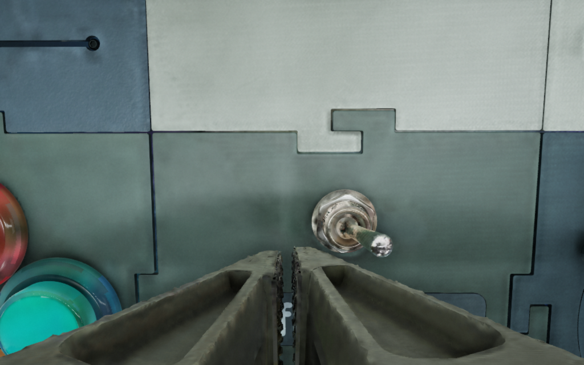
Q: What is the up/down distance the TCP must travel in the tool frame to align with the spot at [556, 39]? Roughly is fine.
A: 5 centimetres up
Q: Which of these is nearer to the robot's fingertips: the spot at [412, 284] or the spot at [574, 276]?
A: The spot at [412, 284]
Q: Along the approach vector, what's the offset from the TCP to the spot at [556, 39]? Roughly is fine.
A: About 3 centimetres
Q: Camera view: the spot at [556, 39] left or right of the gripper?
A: Right
